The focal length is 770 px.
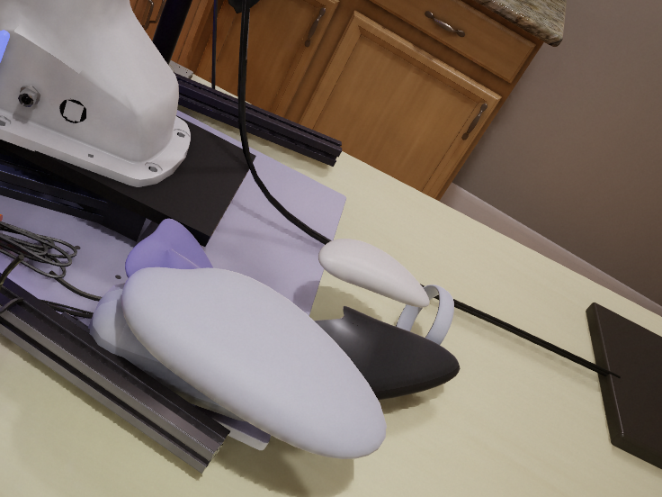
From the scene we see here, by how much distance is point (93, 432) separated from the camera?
0.560m

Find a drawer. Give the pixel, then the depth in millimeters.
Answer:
[470,37], 2132 millimeters

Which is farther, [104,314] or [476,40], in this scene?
[476,40]

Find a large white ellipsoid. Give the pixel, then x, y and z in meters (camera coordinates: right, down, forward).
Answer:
(250,330), at (-0.059, 0.060, 0.561)

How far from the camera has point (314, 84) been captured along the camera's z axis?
2343 mm

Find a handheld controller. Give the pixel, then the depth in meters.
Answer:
(338, 257), 0.703 meters

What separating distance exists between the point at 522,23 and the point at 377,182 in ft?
3.892

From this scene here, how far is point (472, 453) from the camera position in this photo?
2.381 ft

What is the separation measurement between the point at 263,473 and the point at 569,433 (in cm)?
37.6

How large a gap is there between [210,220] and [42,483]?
10.74 inches

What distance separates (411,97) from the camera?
2268 mm

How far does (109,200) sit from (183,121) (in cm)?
13.4

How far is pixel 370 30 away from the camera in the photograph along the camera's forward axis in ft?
7.220

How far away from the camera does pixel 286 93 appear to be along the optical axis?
236.1 centimetres

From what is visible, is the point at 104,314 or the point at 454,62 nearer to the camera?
the point at 104,314

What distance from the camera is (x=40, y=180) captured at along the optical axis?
0.687 meters

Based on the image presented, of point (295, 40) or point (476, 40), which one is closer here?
point (476, 40)

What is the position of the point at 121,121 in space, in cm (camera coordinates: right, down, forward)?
(-18.2, -11.1, 67.0)

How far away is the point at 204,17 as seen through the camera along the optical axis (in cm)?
231.5

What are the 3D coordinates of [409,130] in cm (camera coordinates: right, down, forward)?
(23.6, -35.5, 231.5)
